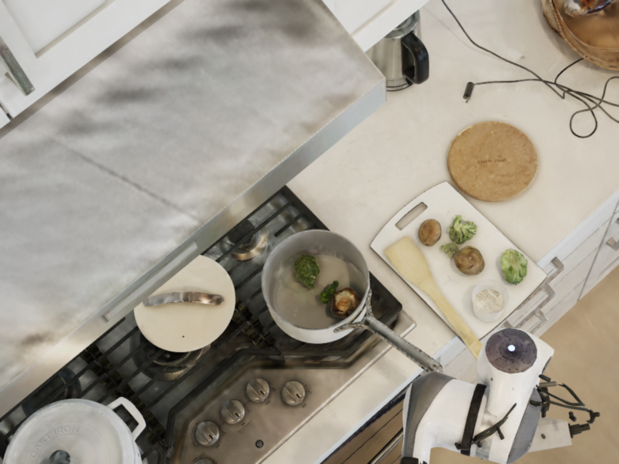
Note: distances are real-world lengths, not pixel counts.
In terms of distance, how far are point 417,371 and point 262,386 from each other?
0.299 meters

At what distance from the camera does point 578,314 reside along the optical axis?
295.4 centimetres

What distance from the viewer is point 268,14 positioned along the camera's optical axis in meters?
1.245

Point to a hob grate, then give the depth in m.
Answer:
(280, 350), 1.960 m

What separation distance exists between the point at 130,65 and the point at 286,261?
2.782 feet

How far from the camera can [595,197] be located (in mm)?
2078

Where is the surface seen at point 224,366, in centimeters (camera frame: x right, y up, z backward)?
(-16.1, -25.6, -195.7)

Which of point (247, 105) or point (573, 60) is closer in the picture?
point (247, 105)

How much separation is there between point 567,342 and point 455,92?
103.3 cm

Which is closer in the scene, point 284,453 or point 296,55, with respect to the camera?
point 296,55

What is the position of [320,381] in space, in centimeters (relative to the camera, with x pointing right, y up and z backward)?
(2.1, -28.6, -196.9)

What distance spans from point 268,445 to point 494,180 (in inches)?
27.67

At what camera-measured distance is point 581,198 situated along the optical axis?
207.9 centimetres

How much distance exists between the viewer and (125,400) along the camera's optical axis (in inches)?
72.50

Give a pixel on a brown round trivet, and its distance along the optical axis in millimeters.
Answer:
[482,156], 2128 millimeters

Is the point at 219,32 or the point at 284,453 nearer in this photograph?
the point at 219,32

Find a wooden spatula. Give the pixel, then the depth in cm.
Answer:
(410, 254), 204.9 cm

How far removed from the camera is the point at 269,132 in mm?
1230

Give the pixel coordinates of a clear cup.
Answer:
[498,285]

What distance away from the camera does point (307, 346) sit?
2.029m

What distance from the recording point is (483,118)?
85.58 inches
